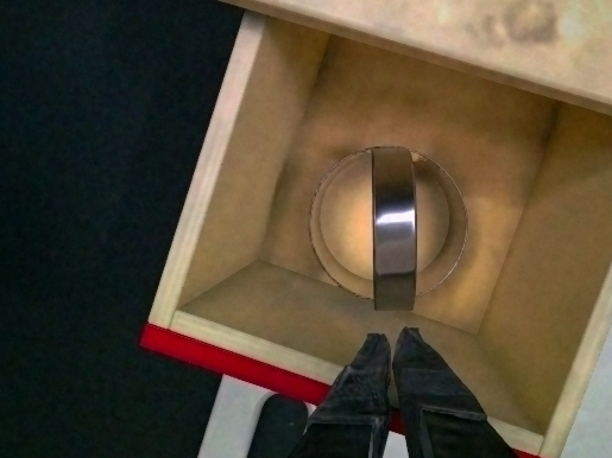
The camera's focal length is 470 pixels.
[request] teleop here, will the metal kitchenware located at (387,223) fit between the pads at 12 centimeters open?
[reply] Yes.
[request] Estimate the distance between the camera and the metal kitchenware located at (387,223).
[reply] About 12.6 centimeters.
